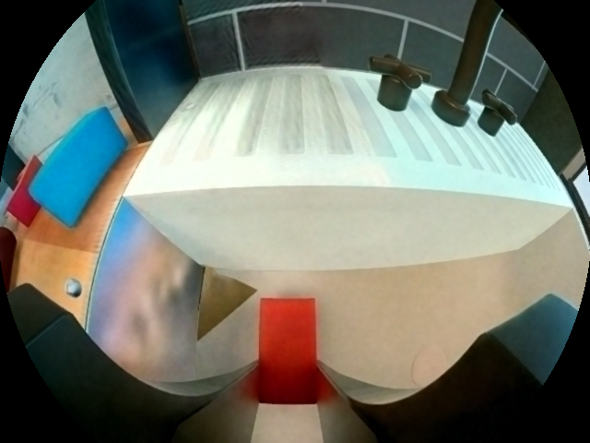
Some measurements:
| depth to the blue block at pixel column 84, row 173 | 58 millimeters. |
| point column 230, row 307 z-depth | 129 millimeters. |
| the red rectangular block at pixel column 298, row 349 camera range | 90 millimeters. |
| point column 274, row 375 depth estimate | 83 millimeters. |
